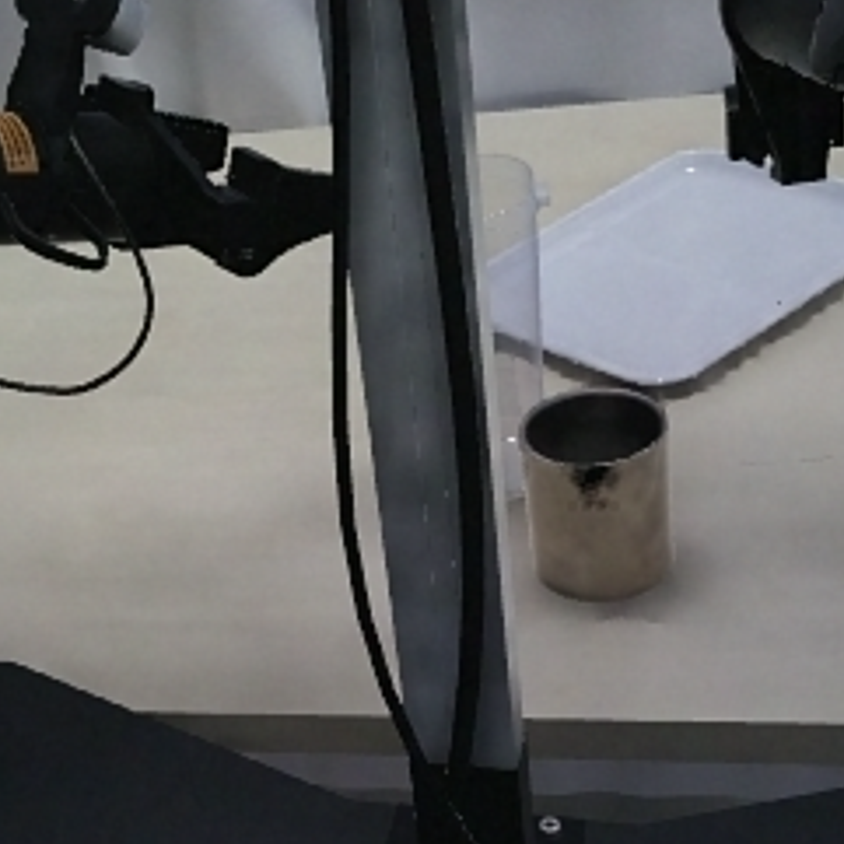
What distance is the rectangular tray from the camera at? Answer: 1.119m or so.
What distance is the metal cup from the camera at? Answer: 0.899m or so.
To pick up the metal cup, how wide is it across? Answer: I'd say 0.068m.
If you measured the metal cup with a tape, what would you get along its longest side? Answer: About 0.105m.
